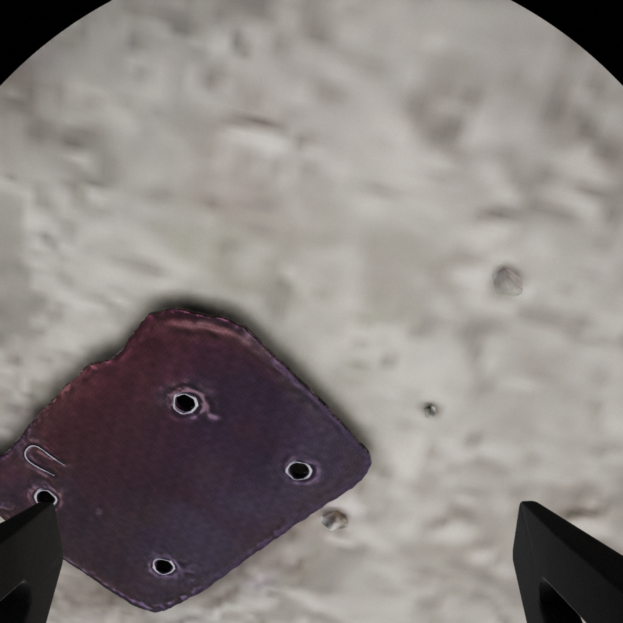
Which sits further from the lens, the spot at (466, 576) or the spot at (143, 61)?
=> The spot at (466, 576) is the more distant one.
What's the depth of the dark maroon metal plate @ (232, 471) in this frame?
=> Estimated at 38.0 centimeters.
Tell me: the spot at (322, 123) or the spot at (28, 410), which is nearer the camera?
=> The spot at (322, 123) is nearer the lens.
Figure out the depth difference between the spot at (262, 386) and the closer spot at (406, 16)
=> 7.5 centimeters more distance.
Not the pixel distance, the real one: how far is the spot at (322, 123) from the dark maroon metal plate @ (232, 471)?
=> They're about 19.9 centimeters apart.
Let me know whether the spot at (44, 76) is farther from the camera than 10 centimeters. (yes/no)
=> yes
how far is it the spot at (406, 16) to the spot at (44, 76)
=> Around 16.2 centimeters, point to point.
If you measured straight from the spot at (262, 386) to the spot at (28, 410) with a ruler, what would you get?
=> My estimate is 14.1 centimeters.
